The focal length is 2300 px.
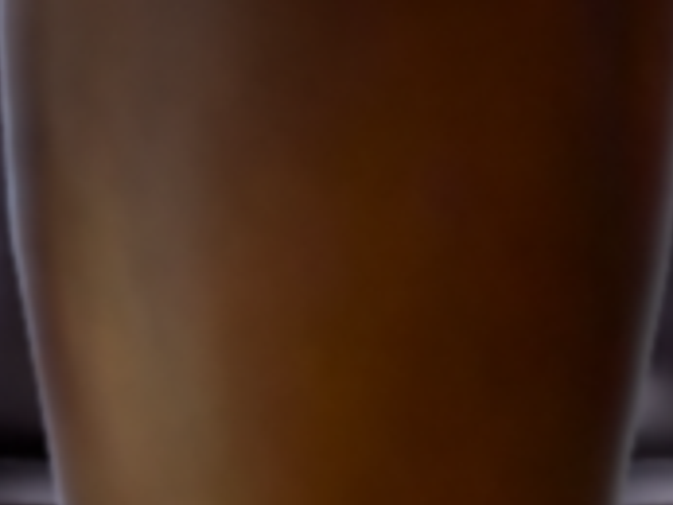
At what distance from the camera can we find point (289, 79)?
10.4 cm

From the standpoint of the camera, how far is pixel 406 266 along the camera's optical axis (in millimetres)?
108

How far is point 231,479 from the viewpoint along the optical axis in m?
0.110

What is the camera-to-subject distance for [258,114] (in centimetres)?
10.5

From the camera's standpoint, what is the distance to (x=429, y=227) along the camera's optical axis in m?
0.107

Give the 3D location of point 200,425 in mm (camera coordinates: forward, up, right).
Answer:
(109, -8, -6)

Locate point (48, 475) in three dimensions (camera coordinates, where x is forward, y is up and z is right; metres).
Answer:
(0.175, -0.017, -0.022)

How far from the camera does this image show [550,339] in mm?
111

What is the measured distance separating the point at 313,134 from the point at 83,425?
0.064 feet

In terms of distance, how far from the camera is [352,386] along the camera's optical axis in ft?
0.357

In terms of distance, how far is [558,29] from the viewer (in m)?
0.105

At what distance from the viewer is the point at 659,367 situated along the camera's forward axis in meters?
0.183

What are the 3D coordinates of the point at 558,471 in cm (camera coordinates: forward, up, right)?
(11.2, -1.0, 1.1)
